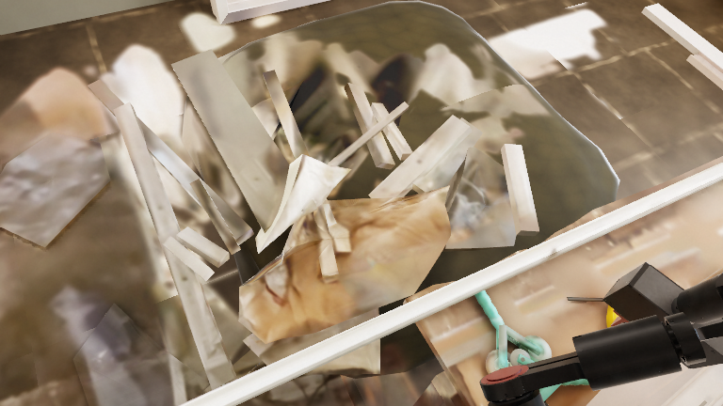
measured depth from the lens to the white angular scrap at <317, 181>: 1.25 m
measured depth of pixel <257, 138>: 1.40 m
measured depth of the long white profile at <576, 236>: 0.90 m
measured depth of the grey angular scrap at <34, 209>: 1.85 m
